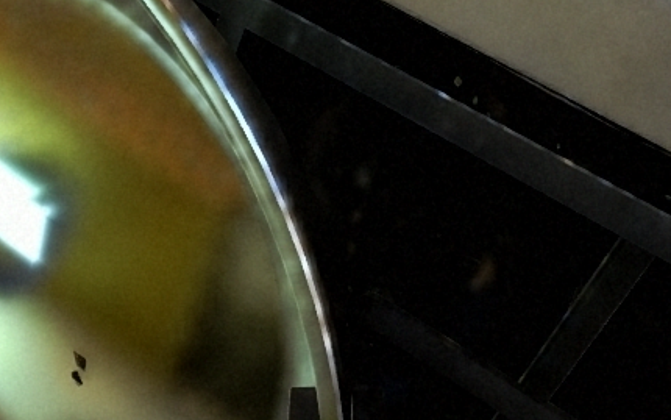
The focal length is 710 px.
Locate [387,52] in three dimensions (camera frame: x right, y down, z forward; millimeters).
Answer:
(16, -50, 234)

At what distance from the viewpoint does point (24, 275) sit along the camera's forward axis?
0.227 m

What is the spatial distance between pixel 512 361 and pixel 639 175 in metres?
0.077

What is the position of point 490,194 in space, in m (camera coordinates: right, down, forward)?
(0.051, -0.004, 0.237)

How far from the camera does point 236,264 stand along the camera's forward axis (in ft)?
0.625

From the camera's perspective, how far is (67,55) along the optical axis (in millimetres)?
196

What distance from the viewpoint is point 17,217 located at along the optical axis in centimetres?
22.1

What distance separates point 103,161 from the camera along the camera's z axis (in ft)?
0.658

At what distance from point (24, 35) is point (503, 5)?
0.426ft

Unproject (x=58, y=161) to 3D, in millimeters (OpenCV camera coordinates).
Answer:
(-81, -14, 208)

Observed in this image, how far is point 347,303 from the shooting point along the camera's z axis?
0.876ft

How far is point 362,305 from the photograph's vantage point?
21.3cm

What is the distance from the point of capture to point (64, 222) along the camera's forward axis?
21.3 cm

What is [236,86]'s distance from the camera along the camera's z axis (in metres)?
0.133
